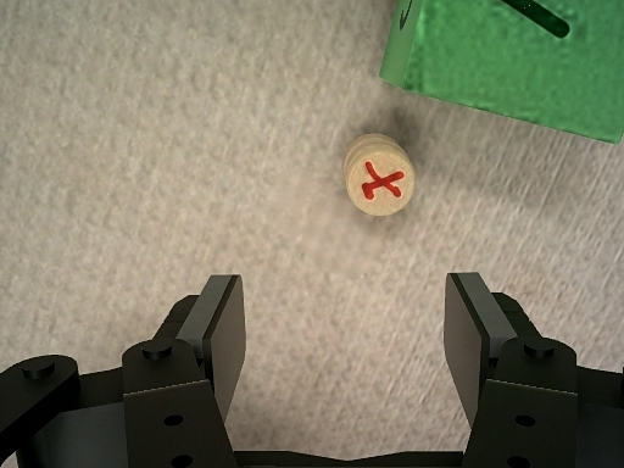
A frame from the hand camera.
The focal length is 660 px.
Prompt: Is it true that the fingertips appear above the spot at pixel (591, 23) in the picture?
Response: No.

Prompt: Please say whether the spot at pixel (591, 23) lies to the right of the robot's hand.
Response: Yes.

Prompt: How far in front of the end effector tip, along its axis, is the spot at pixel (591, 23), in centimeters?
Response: About 5.2 cm.

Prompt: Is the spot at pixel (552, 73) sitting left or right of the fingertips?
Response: Right.

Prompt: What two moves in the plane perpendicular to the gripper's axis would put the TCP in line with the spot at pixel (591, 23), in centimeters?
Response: The gripper should go 6.8 cm right and 6.6 cm up.

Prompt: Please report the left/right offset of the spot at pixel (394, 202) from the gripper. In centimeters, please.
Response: Probably 1.8 cm right.

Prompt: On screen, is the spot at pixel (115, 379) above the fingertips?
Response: No.

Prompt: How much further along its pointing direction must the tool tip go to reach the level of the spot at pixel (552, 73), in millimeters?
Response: 52 mm.

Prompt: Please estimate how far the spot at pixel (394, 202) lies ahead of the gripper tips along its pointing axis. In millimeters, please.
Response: 86 mm ahead.

